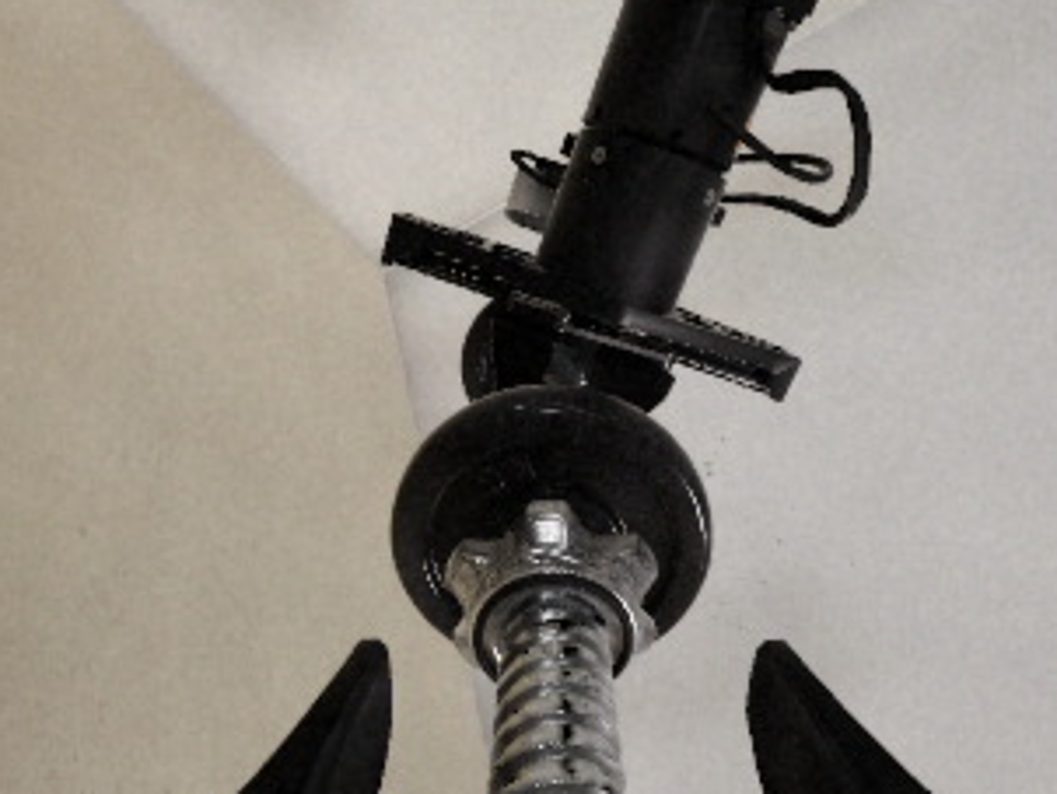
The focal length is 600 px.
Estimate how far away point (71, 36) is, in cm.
52.3
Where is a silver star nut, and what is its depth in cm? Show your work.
Pixel: (561, 550)
Endpoints: (451, 591), (646, 591)
Span in pixels = 646 - 451 = 195 px
Physical span ≈ 4.6 cm
Distance from the camera = focal length · physical span / span in pixels = 600 · 4.6 / 195 = 14.2 cm
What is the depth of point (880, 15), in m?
0.832
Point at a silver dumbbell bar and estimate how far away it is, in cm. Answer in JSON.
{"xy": [547, 704], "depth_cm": 10.7}
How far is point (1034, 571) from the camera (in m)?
0.496
